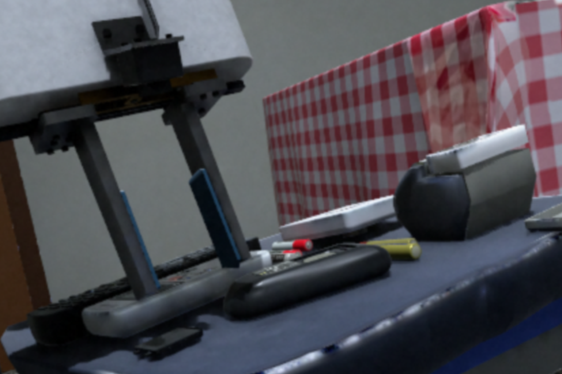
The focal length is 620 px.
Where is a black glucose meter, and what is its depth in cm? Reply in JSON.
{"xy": [344, 261], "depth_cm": 34.2}
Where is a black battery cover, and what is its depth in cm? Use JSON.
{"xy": [157, 347], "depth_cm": 30.7}
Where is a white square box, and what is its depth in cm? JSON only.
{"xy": [354, 221], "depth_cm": 46.7}
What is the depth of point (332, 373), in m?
0.258
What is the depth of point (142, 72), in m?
0.282
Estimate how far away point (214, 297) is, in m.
0.400
